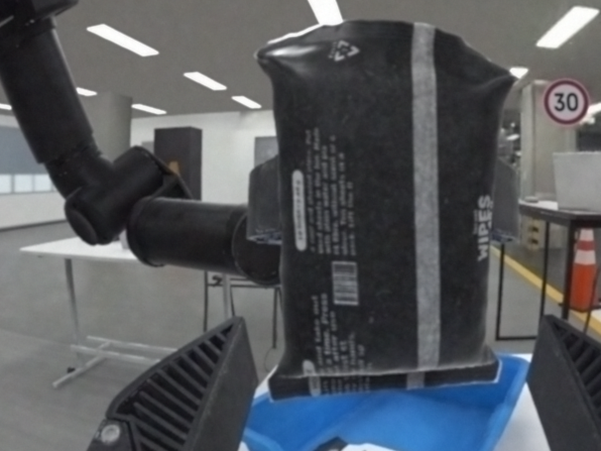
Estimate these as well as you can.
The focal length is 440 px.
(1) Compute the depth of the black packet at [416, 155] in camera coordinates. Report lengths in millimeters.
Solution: 120 mm
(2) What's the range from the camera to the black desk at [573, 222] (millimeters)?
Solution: 1452 mm
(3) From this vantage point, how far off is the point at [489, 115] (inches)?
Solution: 4.7 in
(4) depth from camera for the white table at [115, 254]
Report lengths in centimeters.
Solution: 189.8 cm
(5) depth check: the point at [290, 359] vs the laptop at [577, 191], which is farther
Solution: the laptop at [577, 191]
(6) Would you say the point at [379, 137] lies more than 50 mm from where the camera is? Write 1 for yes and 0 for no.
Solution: 1
